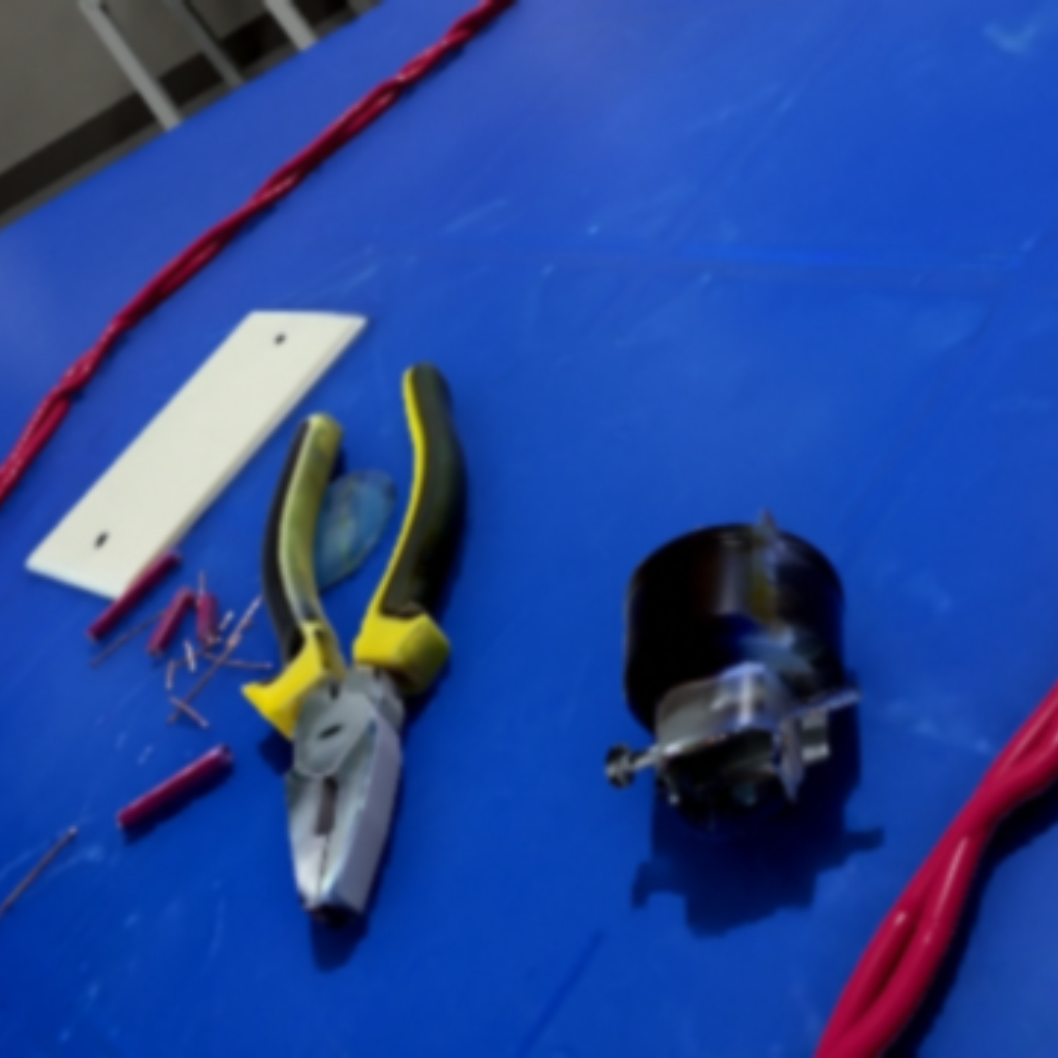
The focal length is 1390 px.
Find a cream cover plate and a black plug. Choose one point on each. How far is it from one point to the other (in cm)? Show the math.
Cream cover plate: at (248, 374), depth: about 43.3 cm
Black plug: at (736, 739), depth: about 21.4 cm
Gap in the image plane: about 15.5 cm
Depth gap = 43.3 - 21.4 = 21.9 cm
Distance = sqrt(gap in the image plane^2 + depth gap^2) = sqrt(15.5^2 + 21.9^2) = 26.8 cm
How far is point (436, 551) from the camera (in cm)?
30.5
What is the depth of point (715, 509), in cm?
28.4
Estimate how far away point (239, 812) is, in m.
0.294
